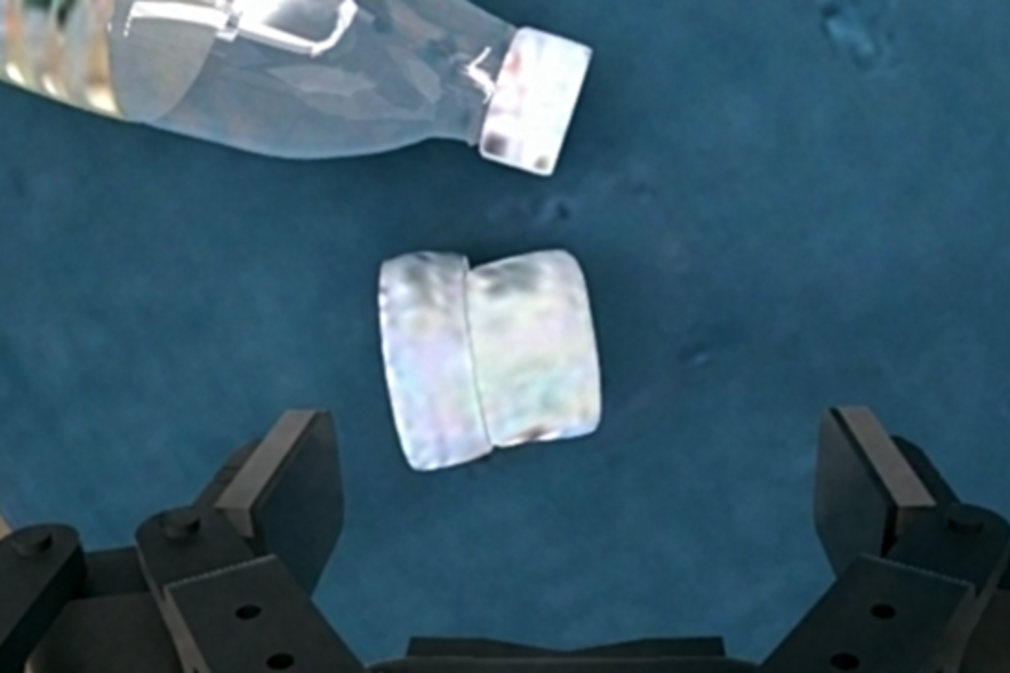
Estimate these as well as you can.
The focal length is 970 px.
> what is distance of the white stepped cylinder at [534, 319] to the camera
0.223 meters, roughly.
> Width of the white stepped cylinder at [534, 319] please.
It measures about 0.028 meters.
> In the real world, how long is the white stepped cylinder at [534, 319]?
Around 0.046 meters long.
